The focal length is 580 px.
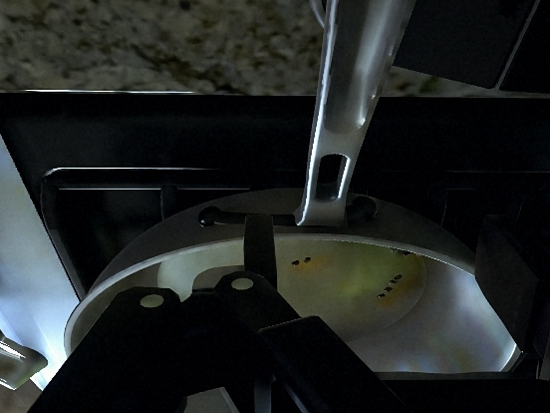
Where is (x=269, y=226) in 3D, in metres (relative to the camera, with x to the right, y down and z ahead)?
(-0.001, 0.005, 0.155)

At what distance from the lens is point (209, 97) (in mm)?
334

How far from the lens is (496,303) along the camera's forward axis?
0.155 meters

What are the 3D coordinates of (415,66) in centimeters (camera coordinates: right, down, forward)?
(5.1, -5.1, 21.3)

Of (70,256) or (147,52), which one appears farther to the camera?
(70,256)

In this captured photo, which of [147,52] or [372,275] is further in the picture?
[372,275]

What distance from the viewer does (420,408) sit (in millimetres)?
92

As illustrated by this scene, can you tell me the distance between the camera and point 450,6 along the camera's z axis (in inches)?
7.58

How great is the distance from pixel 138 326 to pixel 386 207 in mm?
193

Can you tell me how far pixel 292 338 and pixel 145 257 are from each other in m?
0.183

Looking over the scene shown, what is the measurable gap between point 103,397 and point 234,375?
39mm

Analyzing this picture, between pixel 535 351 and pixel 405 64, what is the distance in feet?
0.379

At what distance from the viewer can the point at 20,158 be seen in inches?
12.42

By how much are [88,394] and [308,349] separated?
1.39 inches

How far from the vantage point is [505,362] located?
0.352 meters

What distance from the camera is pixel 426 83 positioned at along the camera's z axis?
0.288 meters

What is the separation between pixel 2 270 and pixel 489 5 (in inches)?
13.33

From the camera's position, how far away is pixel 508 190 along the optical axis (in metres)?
0.331

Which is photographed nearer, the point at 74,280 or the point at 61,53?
the point at 61,53

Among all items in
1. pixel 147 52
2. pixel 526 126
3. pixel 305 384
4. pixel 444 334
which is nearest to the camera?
pixel 305 384

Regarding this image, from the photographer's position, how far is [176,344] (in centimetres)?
11.5

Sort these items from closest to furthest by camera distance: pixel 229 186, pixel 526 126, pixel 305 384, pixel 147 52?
pixel 305 384 < pixel 147 52 < pixel 526 126 < pixel 229 186

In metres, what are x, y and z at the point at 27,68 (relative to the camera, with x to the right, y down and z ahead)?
(-0.118, -0.066, 0.280)
